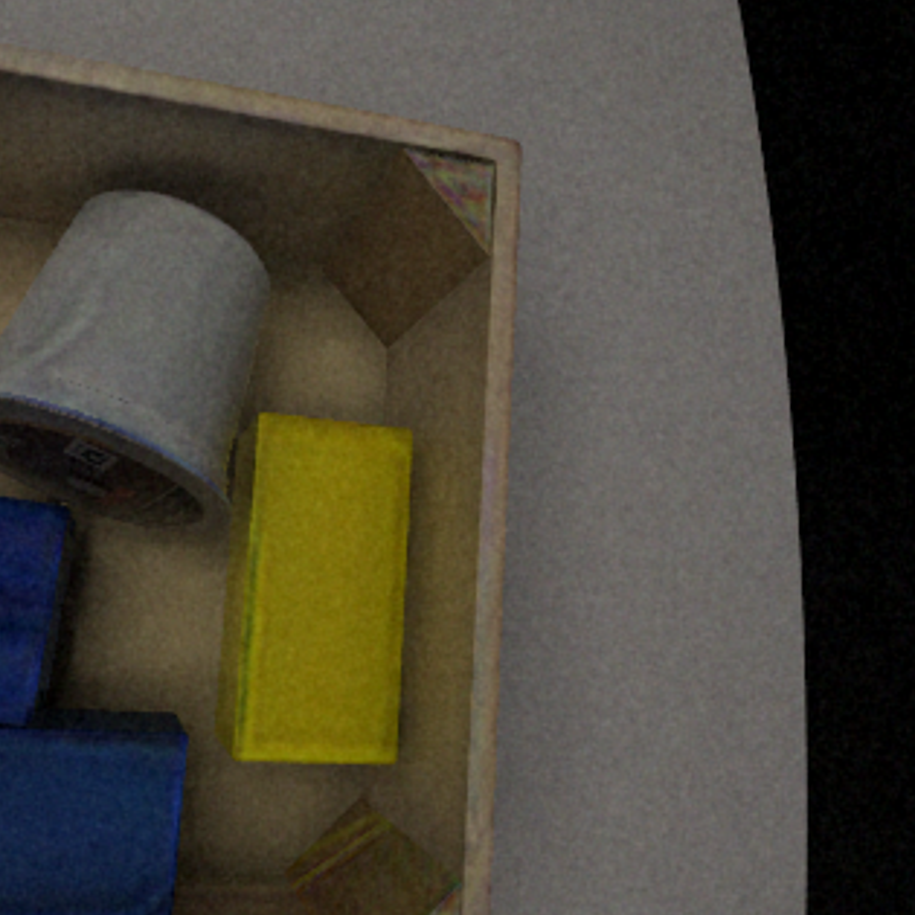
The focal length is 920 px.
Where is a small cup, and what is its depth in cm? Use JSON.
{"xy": [132, 376], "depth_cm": 13.8}
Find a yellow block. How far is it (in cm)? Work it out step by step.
Pixel: (341, 509)
Endpoints: (304, 763), (323, 418)
Size in pixels = √((323 − 304)² + (763 − 418)²) = 346 px
True size ≈ 5.9 cm
Distance = focal length × true size ÷ size in pixels = 920 × 5.9 ÷ 346 = 15.7 cm
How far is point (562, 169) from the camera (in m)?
0.218
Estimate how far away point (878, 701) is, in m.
1.079
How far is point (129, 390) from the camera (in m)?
0.137
